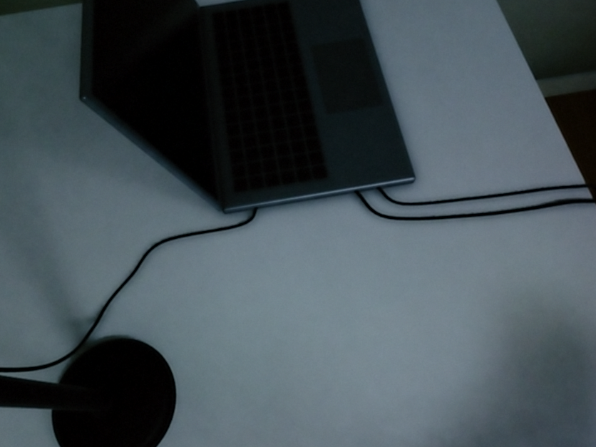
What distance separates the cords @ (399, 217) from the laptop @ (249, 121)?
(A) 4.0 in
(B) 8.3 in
B
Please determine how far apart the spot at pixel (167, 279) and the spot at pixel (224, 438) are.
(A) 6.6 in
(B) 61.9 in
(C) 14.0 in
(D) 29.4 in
A
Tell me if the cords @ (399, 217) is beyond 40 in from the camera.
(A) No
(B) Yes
A
